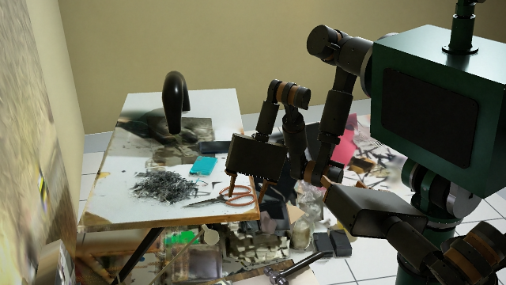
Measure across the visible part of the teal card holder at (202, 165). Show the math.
Physical span ≈ 7.1 cm
Opposite edges: (193, 165), (214, 167)
Apparent span = √((214 − 193)² + (167 − 165)²) = 21 px
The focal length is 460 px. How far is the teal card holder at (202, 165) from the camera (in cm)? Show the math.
Depth = focal length × physical span / apparent span = 460 × 7.1 / 21 = 155.5 cm
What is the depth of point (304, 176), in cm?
131.5
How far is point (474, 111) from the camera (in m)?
0.832
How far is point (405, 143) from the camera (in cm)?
102.8
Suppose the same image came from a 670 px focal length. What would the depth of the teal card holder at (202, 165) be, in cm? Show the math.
Depth = focal length × physical span / apparent span = 670 × 7.1 / 21 = 226.5 cm
